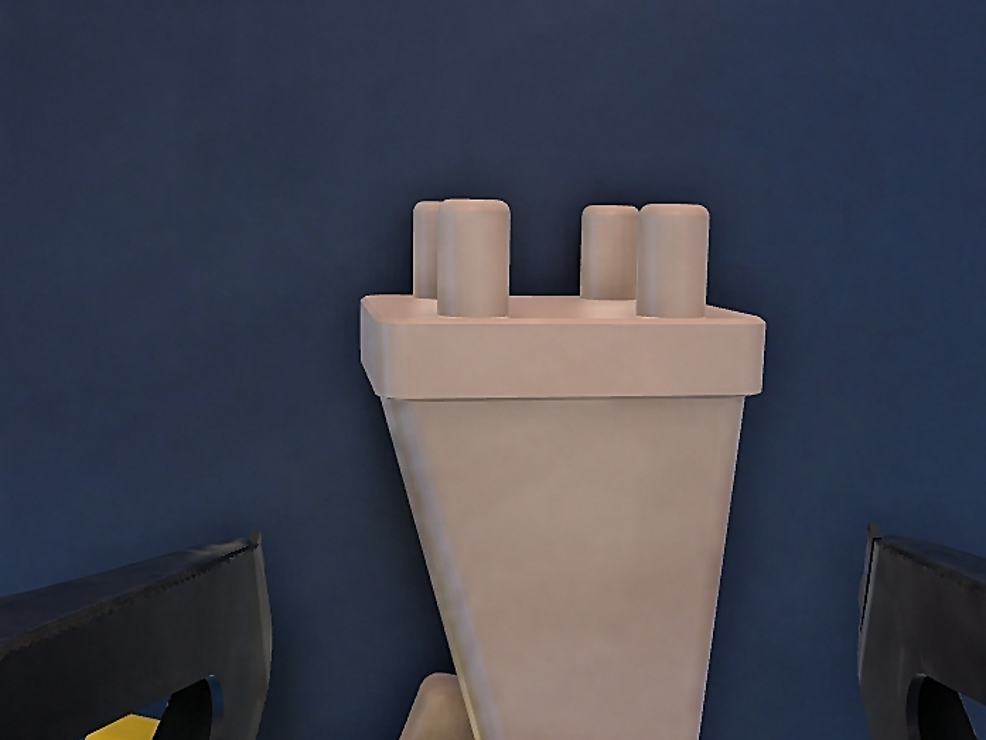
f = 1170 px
Q: How far would my fingertips travel in a straight line to get to the spot at x=477, y=23? No need to be exact. Tell me briefly.
A: Distance from the fingertips to the spot at x=477, y=23: 0.07m.
Q: Along the approach axis, how far is the spot at x=426, y=210 ahead of the jaws? No need to be exact. Answer in a sentence.
A: The forward distance from the fingertips along the tool axis to the spot at x=426, y=210 is 0.02m.
Q: Is the target, the spot at x=426, y=210, left or right of where the fingers are? Answer in a sentence.
A: The lateral correction needed for the spot at x=426, y=210 is to the left.
Q: how far till the fingertips are even with the spot at x=964, y=494
No need to be exact. Answer in a sentence.
A: Ignoring sideways offset, the spot at x=964, y=494 is ahead of the fingertips along the gripper's pointing direction by 0.03m.
Q: With a tolerance of 0.03m, is the gripper pointed at the spot at x=964, y=494?
A: no
